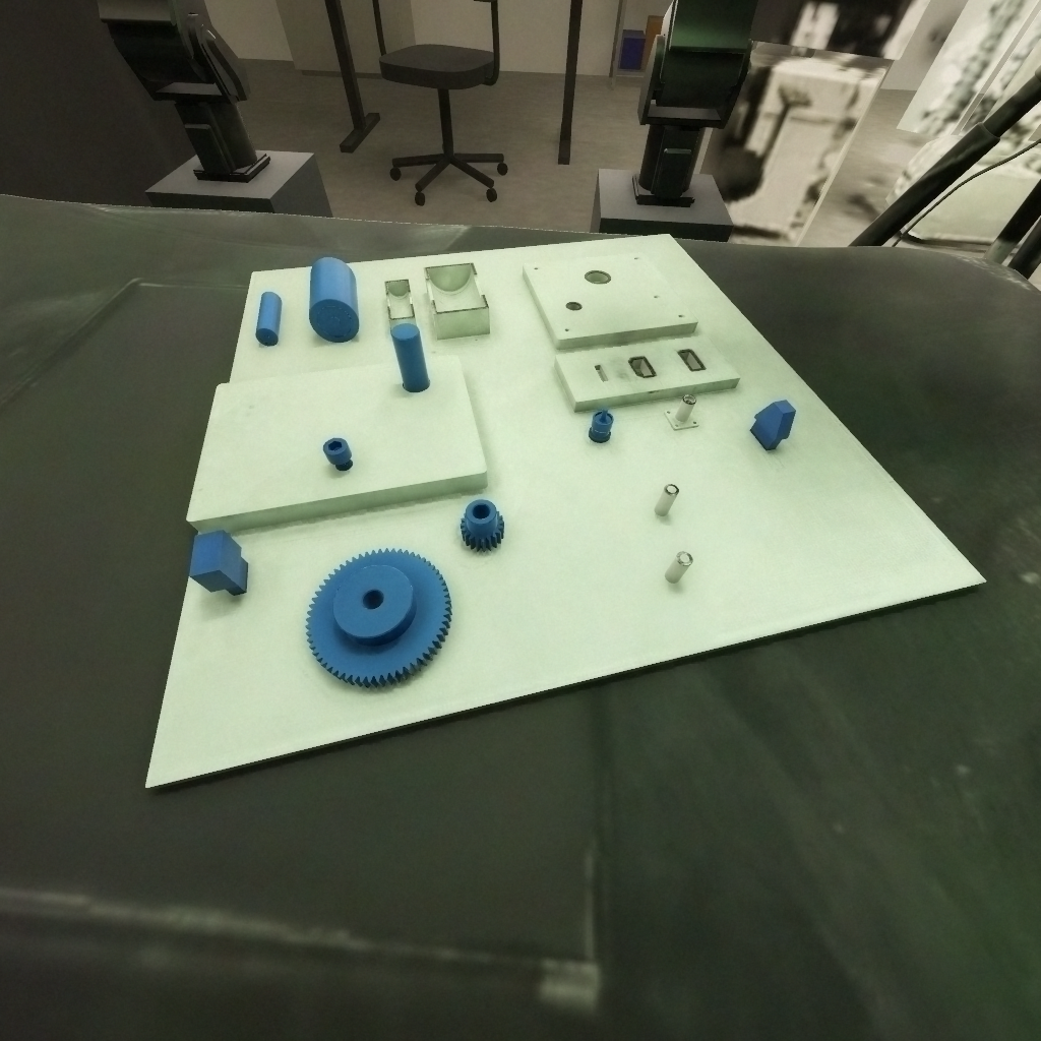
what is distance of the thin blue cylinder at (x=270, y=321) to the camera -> Looks like 30.7 centimetres.
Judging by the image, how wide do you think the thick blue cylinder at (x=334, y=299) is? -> Best guess: 3.2 centimetres.
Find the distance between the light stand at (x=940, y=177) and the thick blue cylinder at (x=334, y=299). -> ~63.5 centimetres
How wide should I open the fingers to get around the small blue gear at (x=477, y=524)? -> Something like 2.2 centimetres.
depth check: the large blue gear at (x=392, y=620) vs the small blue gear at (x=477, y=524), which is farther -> That would be the small blue gear.
